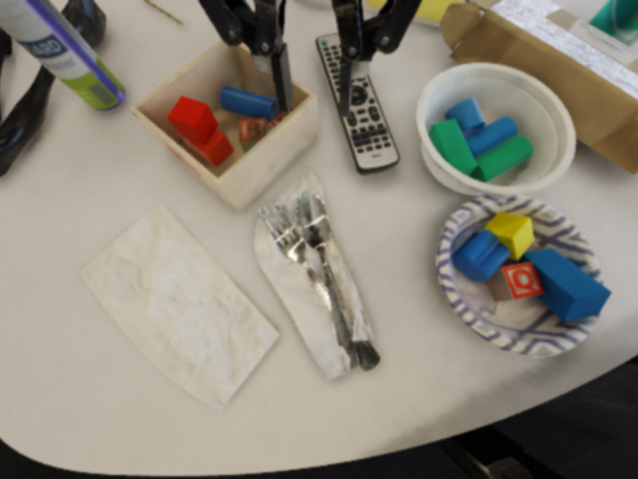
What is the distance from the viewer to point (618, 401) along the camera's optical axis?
86.2 centimetres

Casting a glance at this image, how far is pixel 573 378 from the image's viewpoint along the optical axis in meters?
0.238

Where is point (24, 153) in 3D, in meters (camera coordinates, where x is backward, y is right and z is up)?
(-0.323, -0.351, 0.102)

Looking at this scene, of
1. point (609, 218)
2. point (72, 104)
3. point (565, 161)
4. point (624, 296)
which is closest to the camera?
point (565, 161)

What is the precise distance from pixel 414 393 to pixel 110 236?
35.0 centimetres

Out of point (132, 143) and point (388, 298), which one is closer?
point (388, 298)

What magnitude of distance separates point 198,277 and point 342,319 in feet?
0.504

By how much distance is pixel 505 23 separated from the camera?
278mm

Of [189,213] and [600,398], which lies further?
[600,398]

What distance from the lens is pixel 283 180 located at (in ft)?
1.002

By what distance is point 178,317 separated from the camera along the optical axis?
0.844ft

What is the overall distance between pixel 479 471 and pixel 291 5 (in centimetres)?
58.2

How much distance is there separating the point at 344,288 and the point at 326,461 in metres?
0.149

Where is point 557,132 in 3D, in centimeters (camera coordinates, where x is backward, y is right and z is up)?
(-25.5, 24.2, 10.8)

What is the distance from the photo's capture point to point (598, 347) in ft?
0.803

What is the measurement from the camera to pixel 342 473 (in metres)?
0.829

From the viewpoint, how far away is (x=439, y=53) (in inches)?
14.06

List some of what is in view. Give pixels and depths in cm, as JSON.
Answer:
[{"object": "green cylinder", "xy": [500, 164], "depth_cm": 26.4}, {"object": "blue block", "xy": [586, 300], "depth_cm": 20.2}, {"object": "red cube", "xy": [189, 127], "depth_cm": 25.8}, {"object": "cream napkin", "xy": [324, 341], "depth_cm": 24.1}, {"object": "cream paper towel", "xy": [186, 301], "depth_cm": 26.5}]
